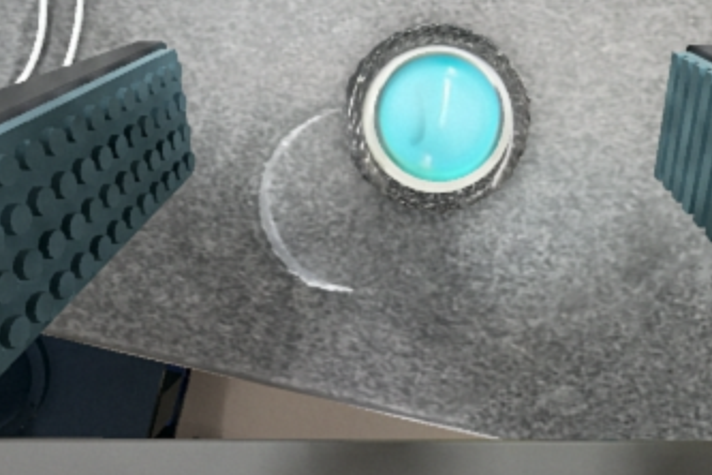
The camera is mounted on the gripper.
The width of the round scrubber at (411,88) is 8.8 centimetres.
